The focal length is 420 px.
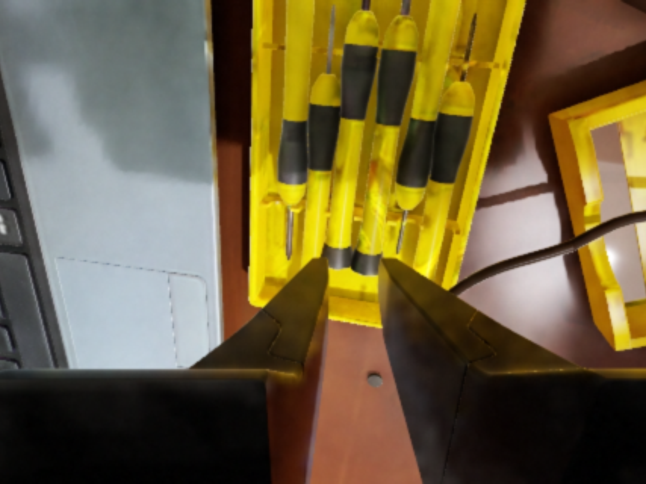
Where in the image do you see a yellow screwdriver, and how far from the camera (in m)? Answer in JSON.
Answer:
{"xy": [363, 59], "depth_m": 0.126}

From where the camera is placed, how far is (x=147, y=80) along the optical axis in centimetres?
13.1

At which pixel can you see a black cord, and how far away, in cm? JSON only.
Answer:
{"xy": [543, 254], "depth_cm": 13.0}

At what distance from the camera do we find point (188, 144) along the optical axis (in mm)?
137

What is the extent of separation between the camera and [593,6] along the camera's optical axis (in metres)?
0.124

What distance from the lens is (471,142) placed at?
0.142m

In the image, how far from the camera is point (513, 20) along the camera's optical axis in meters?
0.115

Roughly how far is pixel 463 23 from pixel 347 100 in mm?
43

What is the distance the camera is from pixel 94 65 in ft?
0.431

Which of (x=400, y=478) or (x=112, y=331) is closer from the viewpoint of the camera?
(x=112, y=331)

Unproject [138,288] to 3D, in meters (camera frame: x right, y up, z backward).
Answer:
(-0.073, -0.018, -0.164)

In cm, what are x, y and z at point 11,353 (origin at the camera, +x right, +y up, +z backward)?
(-14.1, -5.0, -18.8)

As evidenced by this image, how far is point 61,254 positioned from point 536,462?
0.173 metres

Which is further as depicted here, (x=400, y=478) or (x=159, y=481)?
(x=400, y=478)

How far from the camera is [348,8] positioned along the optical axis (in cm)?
13.3

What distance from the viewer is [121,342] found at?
0.177 metres

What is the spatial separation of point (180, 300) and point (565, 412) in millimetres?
146

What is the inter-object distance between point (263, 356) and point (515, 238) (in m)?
0.125

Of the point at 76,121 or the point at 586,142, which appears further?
the point at 76,121
